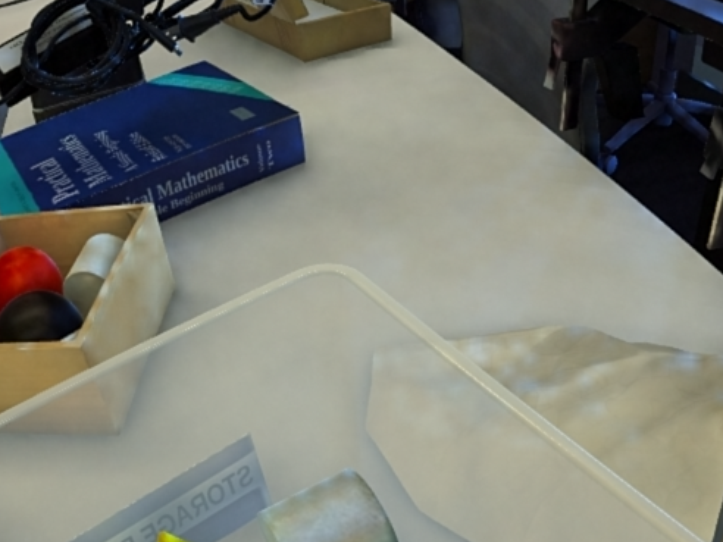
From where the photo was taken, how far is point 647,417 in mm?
266

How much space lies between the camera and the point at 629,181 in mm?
2025

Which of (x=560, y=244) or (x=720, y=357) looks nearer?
(x=720, y=357)

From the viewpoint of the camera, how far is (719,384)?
0.877ft

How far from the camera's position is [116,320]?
1.227 feet

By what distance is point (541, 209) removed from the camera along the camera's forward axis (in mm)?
513

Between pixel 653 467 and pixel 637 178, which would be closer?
pixel 653 467

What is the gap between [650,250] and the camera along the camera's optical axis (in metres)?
0.462

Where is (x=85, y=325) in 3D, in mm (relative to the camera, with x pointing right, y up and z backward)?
(-137, -25, -342)

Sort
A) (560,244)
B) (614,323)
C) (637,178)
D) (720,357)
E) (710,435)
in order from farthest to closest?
(637,178) → (560,244) → (614,323) → (720,357) → (710,435)

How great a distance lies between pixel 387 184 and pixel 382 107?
5.94 inches

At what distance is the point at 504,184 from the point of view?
1.790 ft

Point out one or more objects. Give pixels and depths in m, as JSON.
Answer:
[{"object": "blue book", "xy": [68, 165], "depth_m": 0.538}, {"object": "black cable", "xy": [65, 43], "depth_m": 0.496}]

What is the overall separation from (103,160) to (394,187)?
227mm

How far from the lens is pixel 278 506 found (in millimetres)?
272

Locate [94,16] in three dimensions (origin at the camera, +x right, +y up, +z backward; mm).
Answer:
(-199, 184, -487)

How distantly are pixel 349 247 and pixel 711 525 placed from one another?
323mm

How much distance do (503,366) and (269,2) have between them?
33.1 centimetres
